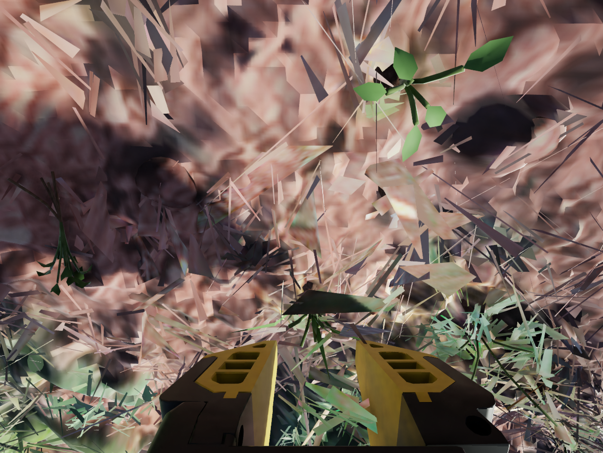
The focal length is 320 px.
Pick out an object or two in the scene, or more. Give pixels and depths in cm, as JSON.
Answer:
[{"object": "tiny green weed", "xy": [384, 60], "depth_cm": 10.9}, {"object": "green grass tuft", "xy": [358, 412], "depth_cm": 12.2}]

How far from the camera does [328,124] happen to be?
5.30 inches

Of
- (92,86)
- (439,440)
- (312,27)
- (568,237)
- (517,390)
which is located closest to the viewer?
(439,440)

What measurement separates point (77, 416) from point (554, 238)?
275 mm

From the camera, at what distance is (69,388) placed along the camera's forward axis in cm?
19.1

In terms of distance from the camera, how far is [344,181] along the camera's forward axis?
0.14 meters

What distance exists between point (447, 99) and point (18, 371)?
0.29 metres

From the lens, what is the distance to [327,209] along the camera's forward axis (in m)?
0.16

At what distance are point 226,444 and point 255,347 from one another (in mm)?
69

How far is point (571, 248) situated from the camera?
16.3 centimetres

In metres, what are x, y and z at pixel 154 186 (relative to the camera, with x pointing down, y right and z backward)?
(-0.017, -0.062, -0.134)

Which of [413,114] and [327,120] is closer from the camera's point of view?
[413,114]

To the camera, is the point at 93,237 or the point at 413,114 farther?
the point at 93,237

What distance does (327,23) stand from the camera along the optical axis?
0.11m

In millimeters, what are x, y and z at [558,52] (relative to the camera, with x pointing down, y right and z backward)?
(-59, 87, -108)

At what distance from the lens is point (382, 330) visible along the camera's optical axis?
18.0 cm

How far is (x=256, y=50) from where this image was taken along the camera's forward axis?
0.11 meters

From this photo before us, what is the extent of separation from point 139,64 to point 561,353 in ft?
0.94
